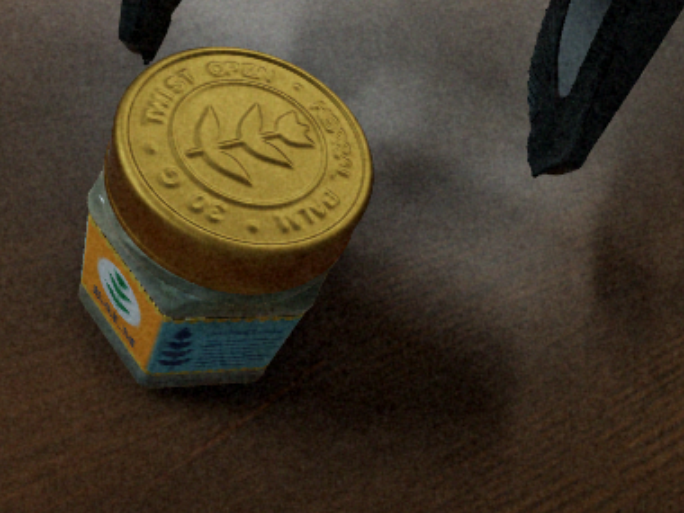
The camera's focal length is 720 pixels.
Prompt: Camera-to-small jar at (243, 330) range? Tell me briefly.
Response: Roughly 0.115 meters from the viewpoint.

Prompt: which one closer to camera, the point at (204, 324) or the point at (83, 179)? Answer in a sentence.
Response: That would be the point at (204, 324).

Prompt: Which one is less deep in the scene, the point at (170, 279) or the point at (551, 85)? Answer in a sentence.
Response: The nearer one is the point at (170, 279).

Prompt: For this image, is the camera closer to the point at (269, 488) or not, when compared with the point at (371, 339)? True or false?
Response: true

